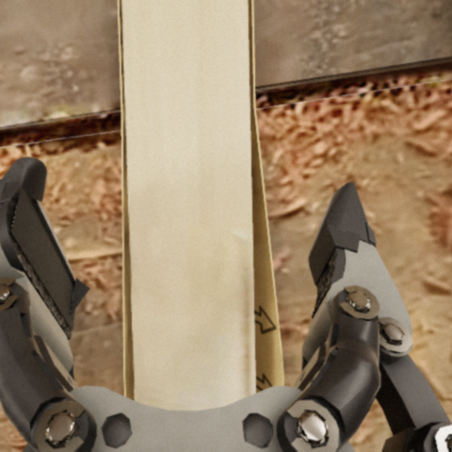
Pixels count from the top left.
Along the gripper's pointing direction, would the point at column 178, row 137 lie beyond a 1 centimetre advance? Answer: Yes
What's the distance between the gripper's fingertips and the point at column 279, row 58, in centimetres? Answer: Distance is 8.4 centimetres.
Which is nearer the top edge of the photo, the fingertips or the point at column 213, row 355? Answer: The fingertips are closer to the top edge than the point at column 213, row 355.
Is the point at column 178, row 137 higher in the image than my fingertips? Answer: Yes.
